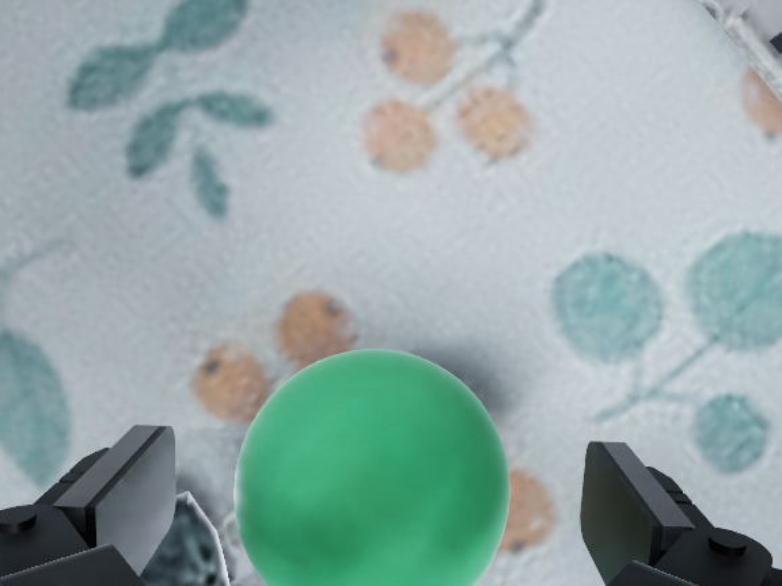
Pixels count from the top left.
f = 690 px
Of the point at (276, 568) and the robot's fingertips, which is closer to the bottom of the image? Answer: The point at (276, 568).
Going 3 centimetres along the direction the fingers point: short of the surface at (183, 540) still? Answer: No.
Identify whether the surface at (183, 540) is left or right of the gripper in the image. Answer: Left.
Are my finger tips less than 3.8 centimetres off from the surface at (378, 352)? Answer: Yes.
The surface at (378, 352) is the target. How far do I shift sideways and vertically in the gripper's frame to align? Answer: 0.1 centimetres to the left, then 2.3 centimetres up.
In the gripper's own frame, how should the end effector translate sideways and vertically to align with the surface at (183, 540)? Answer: 4.9 centimetres to the left, then 2.7 centimetres down.
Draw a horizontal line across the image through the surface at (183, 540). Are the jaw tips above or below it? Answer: Above.
